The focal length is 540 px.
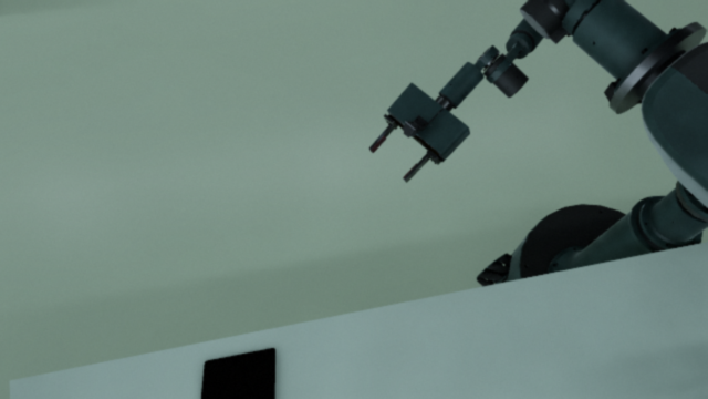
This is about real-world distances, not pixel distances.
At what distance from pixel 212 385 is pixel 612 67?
0.85 m

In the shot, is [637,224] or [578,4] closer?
[578,4]

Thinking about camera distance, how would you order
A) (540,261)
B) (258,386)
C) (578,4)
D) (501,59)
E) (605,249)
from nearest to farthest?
1. (578,4)
2. (258,386)
3. (501,59)
4. (605,249)
5. (540,261)

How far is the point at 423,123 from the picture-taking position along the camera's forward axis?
1.05m

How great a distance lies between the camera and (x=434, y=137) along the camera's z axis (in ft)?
3.43

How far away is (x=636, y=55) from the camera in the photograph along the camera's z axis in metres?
0.82

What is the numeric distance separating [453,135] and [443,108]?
6.0cm

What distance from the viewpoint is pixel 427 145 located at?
3.446ft

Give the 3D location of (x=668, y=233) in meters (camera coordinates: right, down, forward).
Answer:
(0.679, 0.073, 1.169)

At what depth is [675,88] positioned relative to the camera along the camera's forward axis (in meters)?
0.74

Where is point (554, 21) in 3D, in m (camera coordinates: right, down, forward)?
(0.333, -0.295, 0.899)

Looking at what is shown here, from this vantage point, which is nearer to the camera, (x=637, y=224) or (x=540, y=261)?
(x=637, y=224)

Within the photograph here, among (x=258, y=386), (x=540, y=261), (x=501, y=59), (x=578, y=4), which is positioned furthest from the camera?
(x=540, y=261)

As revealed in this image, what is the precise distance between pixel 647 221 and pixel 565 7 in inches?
22.53

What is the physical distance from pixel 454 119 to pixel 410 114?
0.281ft

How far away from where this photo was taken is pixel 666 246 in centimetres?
118.1

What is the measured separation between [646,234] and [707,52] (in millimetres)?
576

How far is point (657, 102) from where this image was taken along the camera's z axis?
75.2 cm

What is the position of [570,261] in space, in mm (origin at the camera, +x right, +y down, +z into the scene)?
(623, 177, 1559)

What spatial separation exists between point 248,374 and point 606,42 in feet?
2.66

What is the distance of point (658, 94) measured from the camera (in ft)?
2.47

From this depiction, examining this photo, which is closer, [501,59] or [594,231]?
[501,59]

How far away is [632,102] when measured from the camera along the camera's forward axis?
0.88m
